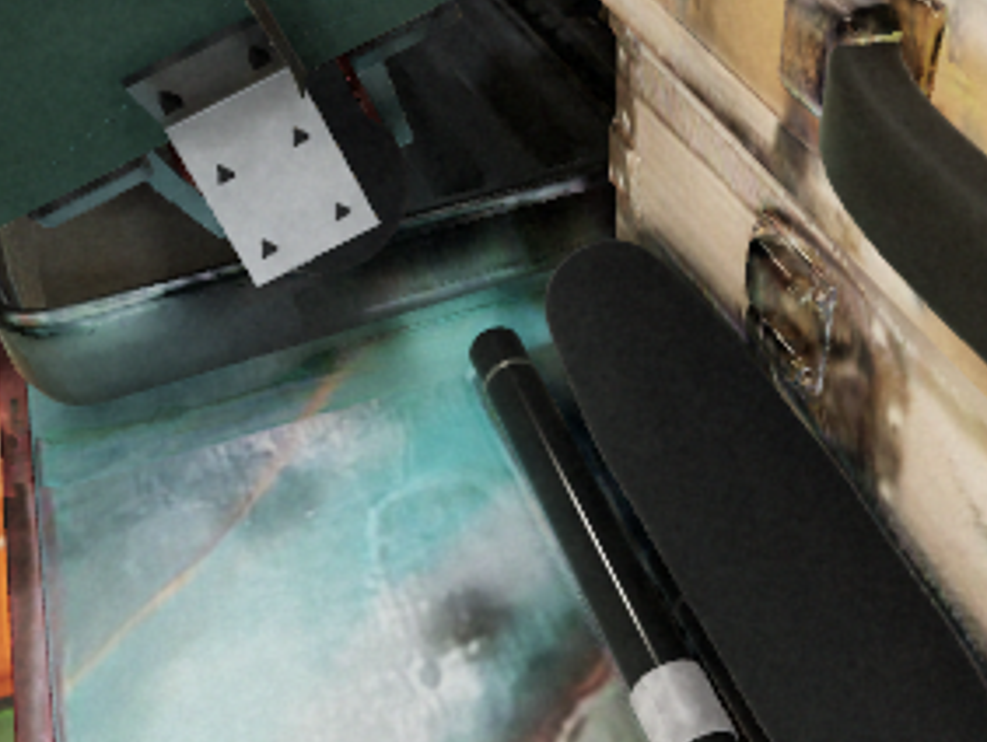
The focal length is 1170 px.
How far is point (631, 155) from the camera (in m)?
0.406
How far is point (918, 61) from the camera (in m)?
0.202
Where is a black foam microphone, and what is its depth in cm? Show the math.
Pixel: (701, 453)
Edge pixels: (690, 603), (855, 493)
Apparent size = sqrt((855 - 690)**2 + (603 - 493)**2) = 198 px
Real size ~ 5.3 cm
Depth = focal length * real size / apparent size = 1170 * 5.3 / 198 = 31.3 cm
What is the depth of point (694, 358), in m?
0.343
